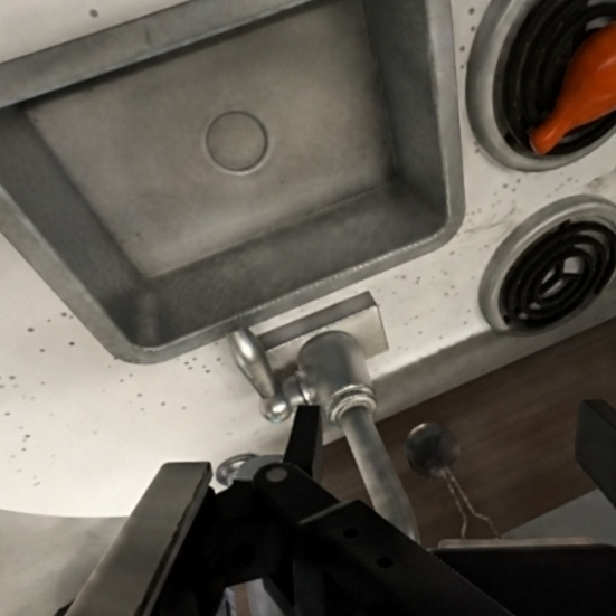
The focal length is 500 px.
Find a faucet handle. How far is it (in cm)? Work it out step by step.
Location: (236, 337)
Edge pixels: (241, 323), (288, 416)
Apparent size = sqrt((288 - 241)^2 + (416 - 323)^2) = 104 px
True size ≈ 7.1 cm
Distance = focal length * true size / apparent size = 500 * 7.1 / 104 = 34.1 cm
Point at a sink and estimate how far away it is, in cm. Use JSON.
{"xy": [311, 143], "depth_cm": 34.5}
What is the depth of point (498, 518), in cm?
39.1
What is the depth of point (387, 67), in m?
0.315
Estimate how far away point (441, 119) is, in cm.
29.2
